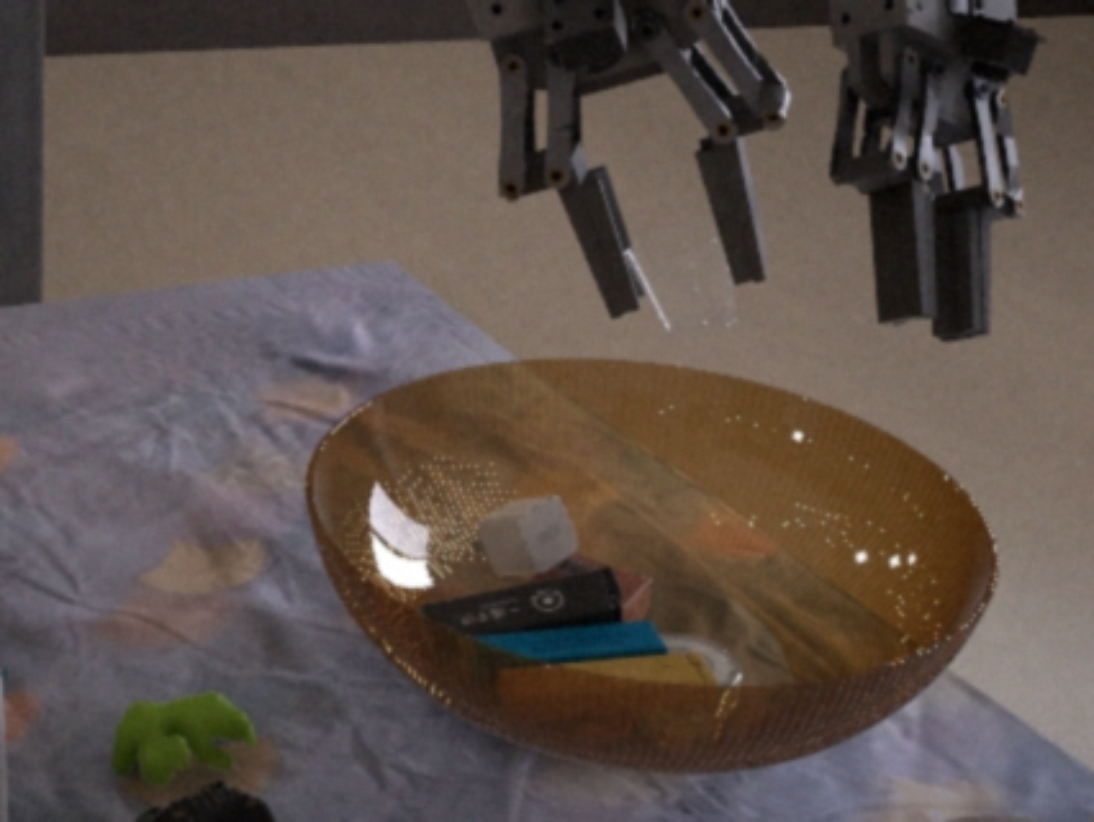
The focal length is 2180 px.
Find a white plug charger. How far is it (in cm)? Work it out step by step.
Location: (504, 530)
Endpoints: (518, 501), (527, 572)
Span in the image = √((527 − 518)² + (572 − 501)²) = 72 px
Actual span ≈ 3.1 cm
Distance = focal length × actual span / span in the image = 2180 × 3.1 / 72 = 93.9 cm
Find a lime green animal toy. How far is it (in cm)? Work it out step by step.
Location: (199, 720)
Endpoints: (113, 748), (253, 728)
Span in the image = √((253 − 113)² + (748 − 728)²) = 141 px
Actual span ≈ 5.1 cm
Distance = focal length × actual span / span in the image = 2180 × 5.1 / 141 = 78.9 cm
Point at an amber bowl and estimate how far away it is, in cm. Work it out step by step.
Location: (835, 568)
Endpoints: (311, 520), (983, 616)
Span in the image = √((983 − 311)² + (616 − 520)²) = 679 px
Actual span ≈ 26.4 cm
Distance = focal length × actual span / span in the image = 2180 × 26.4 / 679 = 84.8 cm
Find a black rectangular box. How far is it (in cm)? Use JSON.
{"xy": [571, 607], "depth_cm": 86.1}
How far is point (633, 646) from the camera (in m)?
0.845
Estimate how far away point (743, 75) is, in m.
0.818
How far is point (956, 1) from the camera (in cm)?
96.8
